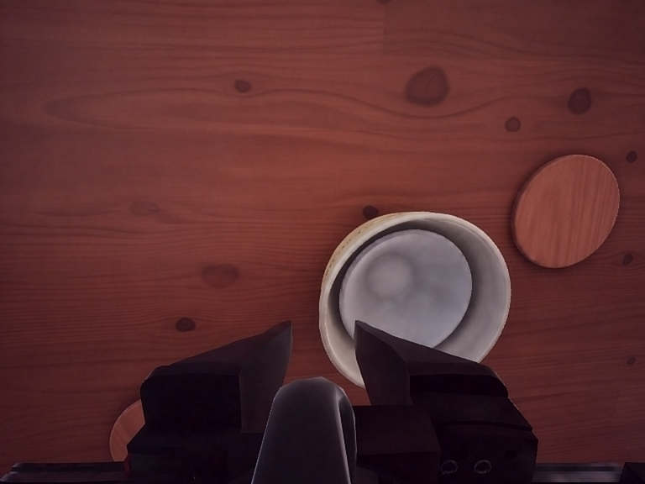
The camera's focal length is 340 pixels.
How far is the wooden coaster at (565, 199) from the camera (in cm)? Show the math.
Actual size ≈ 8.8 cm
Edges: (522, 254), (608, 168)
Apparent size = √((608 − 522)² + (254 − 168)²) = 122 px
Distance from the camera = focal length × actual size / apparent size = 340 × 8.8 / 122 = 24.5 cm
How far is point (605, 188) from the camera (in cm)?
25.5
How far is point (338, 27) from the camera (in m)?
0.206
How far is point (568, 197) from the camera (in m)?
0.253
